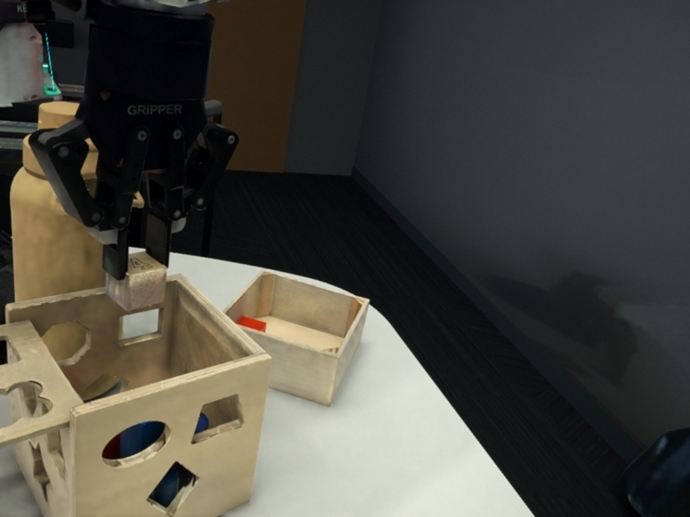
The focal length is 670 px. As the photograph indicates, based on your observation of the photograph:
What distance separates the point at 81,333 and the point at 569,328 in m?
1.772

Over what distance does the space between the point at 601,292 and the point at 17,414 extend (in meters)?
1.759

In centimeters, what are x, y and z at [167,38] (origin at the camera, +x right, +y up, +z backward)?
(-9.8, 12.1, -36.6)

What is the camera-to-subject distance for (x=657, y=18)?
1.762 meters

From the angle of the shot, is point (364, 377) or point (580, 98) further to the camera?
point (580, 98)

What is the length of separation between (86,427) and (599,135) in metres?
1.861

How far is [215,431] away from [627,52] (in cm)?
178.0

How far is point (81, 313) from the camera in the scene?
0.512 metres

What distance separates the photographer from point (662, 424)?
1.747 meters

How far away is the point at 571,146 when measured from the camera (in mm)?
2068

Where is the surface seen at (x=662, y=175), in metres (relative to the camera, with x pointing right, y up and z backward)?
(0.832, 0.218, -1.747)

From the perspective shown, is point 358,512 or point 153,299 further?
point 358,512

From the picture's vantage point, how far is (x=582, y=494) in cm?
170.5

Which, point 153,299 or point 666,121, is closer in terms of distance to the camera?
point 153,299

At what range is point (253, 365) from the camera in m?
0.467

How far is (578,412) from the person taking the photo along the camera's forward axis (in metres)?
2.032

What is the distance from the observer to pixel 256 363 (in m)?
0.468

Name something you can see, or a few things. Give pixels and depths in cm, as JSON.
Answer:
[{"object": "wooden shape sorter", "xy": [204, 349], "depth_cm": 53.5}, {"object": "natural wood block", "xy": [143, 291], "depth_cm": 45.1}]
